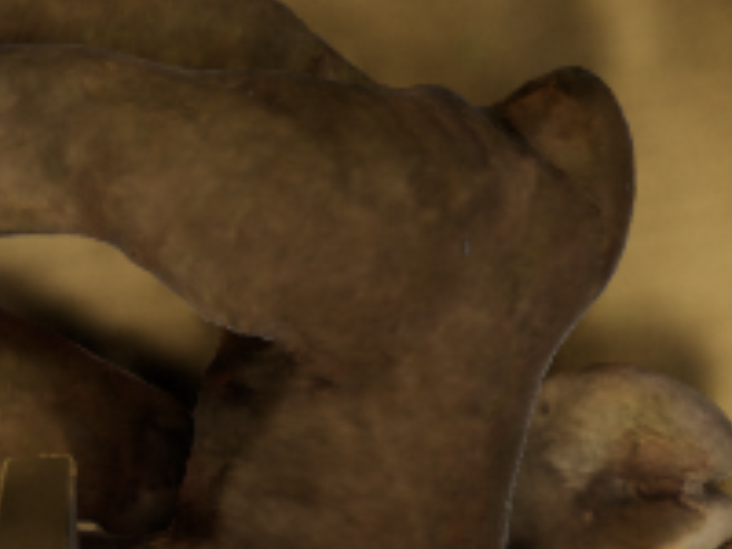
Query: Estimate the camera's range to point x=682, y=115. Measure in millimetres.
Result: Roughly 273 millimetres.
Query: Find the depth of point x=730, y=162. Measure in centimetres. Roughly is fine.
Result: Approximately 28 centimetres.
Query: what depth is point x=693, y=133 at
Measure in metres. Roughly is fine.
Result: About 0.27 metres from the camera.
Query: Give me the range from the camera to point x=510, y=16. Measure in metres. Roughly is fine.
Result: Roughly 0.26 metres from the viewpoint.
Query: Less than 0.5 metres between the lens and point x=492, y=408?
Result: Yes
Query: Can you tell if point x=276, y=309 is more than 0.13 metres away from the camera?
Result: Yes
